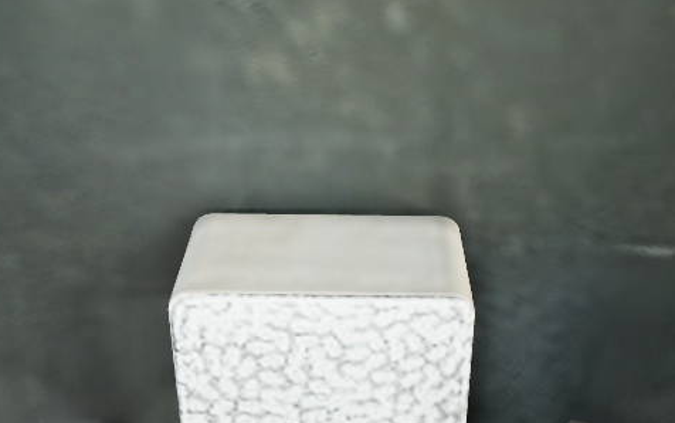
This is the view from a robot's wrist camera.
What's the camera's distance to the point at (468, 156)? -> The point at (468, 156) sits 12.7 cm from the camera.
What's the camera's distance to the point at (247, 195)? -> The point at (247, 195) sits 13.0 cm from the camera.
What's the camera's distance to the point at (589, 64)? -> The point at (589, 64) sits 12.1 cm from the camera.
What's the camera's distance to the point at (289, 87)? -> The point at (289, 87) sits 12.3 cm from the camera.
What's the camera's distance to the point at (268, 261)? -> The point at (268, 261) sits 11.9 cm from the camera.
What's the camera's distance to the point at (485, 216)? -> The point at (485, 216) sits 13.1 cm from the camera.
